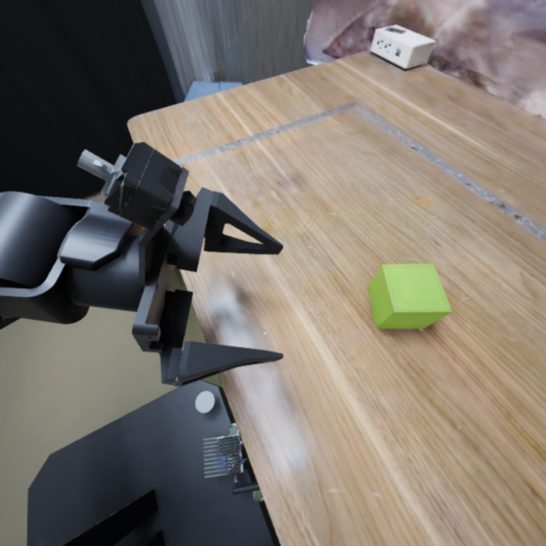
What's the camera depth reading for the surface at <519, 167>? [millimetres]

398 millimetres.

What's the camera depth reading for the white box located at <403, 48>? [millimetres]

566 millimetres.

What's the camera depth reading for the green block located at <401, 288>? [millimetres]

238 millimetres.

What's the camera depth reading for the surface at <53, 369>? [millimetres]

1108 millimetres.

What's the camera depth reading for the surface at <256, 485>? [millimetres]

601 millimetres.

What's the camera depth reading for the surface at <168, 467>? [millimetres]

711 millimetres.

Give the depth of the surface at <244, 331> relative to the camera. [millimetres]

278 millimetres.

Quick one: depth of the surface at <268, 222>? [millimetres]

361 millimetres.

